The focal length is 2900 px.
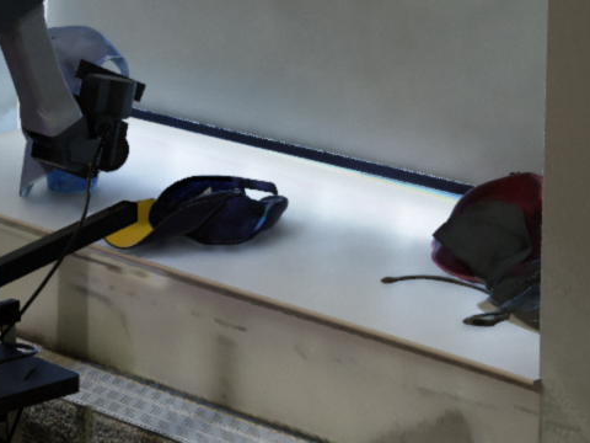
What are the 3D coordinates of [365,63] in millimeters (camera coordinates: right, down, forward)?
(96, -215, 3952)

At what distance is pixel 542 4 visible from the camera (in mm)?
3756

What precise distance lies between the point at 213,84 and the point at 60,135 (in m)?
0.51

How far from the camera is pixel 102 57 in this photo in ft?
12.89

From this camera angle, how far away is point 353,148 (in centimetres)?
401.3

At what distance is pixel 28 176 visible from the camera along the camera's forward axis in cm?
394.7

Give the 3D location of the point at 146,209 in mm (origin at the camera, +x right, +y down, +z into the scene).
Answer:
(-198, -16, 3872)

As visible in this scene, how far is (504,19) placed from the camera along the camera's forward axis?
12.453ft

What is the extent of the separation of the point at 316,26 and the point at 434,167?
0.855 feet

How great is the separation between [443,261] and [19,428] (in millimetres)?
589

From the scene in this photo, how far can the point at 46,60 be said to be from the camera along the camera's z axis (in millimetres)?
3658

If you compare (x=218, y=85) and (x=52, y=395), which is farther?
(x=218, y=85)

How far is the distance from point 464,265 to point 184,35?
2.271 ft

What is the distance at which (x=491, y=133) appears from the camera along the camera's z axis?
3.85 metres

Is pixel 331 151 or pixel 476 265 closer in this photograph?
pixel 476 265

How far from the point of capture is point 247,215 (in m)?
3.79

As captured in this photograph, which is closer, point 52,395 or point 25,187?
point 52,395
